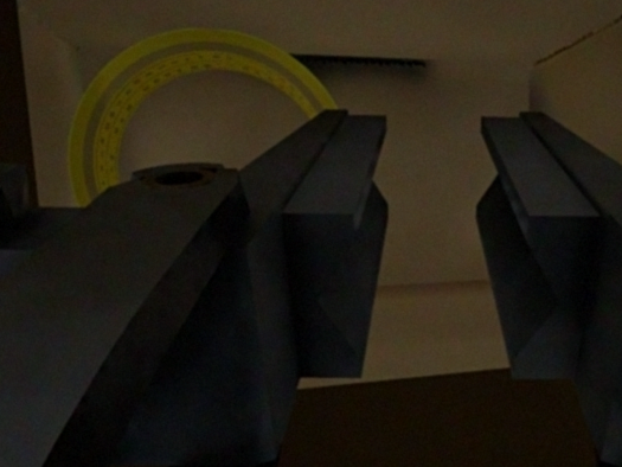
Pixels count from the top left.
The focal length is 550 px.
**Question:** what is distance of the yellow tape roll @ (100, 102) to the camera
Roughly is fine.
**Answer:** Roughly 0.21 meters.

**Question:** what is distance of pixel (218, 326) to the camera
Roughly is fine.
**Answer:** Roughly 0.05 meters.

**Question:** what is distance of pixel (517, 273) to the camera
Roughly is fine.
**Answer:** Roughly 0.07 meters.

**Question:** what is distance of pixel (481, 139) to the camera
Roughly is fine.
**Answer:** Roughly 0.25 meters.

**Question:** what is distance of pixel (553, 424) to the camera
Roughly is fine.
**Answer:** Roughly 0.10 meters.

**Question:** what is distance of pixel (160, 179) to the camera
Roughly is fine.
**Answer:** Roughly 0.05 meters.

